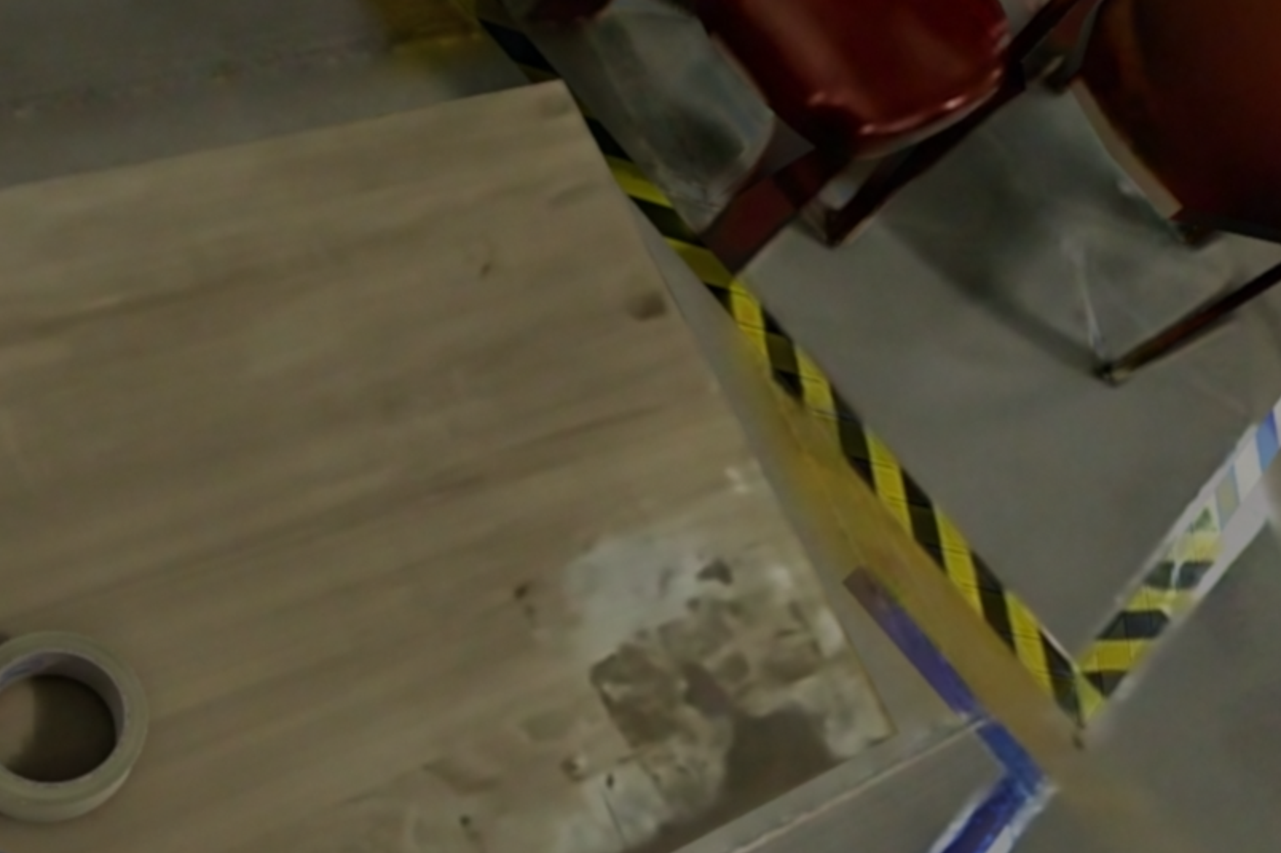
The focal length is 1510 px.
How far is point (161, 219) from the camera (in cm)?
103.5
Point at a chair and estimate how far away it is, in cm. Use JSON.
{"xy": [1230, 153], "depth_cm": 202.7}
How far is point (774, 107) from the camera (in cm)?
180.2
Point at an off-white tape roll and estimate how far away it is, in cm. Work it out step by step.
Pixel: (96, 785)
Endpoints: (51, 631), (51, 820)
Apparent size = 820 − 631 = 189 px
Actual size ≈ 10.8 cm
Depth = focal length × actual size ÷ apparent size = 1510 × 10.8 ÷ 189 = 86.3 cm
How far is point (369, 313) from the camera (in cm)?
107.8
